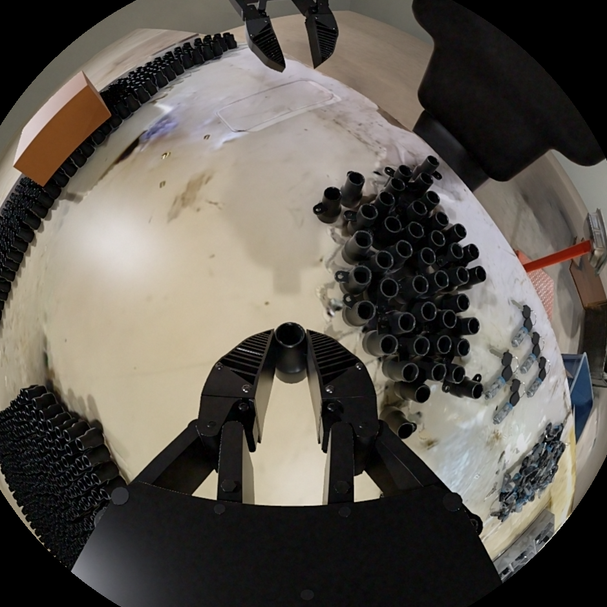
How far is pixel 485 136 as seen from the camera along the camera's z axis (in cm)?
22.4

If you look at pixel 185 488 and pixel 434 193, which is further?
pixel 434 193

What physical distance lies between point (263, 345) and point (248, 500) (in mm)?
79

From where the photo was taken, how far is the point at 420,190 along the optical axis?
0.767 feet

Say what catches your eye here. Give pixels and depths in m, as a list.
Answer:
- carton (106,113): 0.219 m
- black stepped cylinder (292,355): 0.135 m

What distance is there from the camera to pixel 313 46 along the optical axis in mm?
135

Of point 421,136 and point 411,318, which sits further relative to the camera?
point 421,136

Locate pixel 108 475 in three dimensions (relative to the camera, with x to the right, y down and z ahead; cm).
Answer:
(-25.6, 22.9, 17.9)

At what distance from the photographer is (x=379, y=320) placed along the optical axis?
21.3cm

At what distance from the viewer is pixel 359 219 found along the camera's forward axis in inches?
8.66

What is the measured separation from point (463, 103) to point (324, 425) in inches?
17.43

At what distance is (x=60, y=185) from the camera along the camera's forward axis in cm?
24.6

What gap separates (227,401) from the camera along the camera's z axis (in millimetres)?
80

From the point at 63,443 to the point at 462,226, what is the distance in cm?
59.0

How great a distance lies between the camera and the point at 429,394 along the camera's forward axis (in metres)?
0.190

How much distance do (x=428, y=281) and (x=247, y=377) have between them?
19.8 centimetres

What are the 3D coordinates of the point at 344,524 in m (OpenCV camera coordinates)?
(0.008, 0.041, 0.030)

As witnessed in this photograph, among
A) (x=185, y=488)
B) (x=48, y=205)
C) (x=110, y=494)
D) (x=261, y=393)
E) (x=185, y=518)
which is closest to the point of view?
(x=185, y=518)
